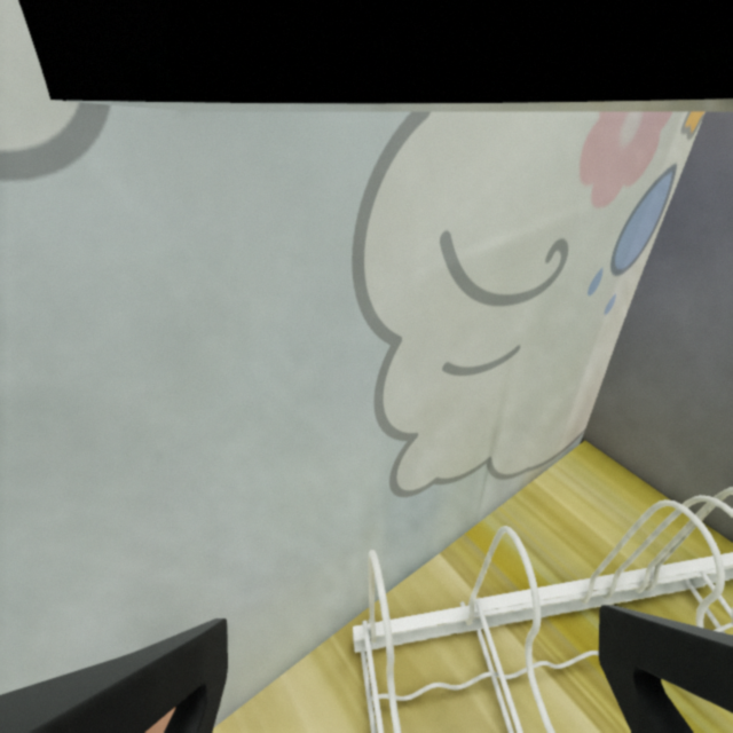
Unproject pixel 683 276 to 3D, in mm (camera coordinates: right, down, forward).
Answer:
(250, -71, 372)

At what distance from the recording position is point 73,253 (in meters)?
0.128

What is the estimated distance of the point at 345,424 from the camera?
246mm

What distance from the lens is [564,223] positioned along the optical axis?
0.273 meters

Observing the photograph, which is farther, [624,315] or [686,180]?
[624,315]

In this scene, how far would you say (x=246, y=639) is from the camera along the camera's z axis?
0.304m

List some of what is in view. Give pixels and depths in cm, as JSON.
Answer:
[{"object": "white wire rack", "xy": [491, 611], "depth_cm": 37.6}]

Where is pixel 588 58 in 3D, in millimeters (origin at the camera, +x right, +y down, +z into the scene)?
(11, -15, 23)

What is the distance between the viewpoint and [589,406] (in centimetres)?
50.2

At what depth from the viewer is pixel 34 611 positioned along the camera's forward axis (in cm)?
18.5

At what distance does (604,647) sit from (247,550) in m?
0.188

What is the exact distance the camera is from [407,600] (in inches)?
16.31

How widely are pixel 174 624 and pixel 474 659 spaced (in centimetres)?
25.1

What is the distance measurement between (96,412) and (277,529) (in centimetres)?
13.3

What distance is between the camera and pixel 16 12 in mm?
98

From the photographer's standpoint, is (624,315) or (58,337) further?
(624,315)

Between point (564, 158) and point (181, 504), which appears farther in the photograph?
point (564, 158)

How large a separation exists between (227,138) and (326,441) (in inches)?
5.96
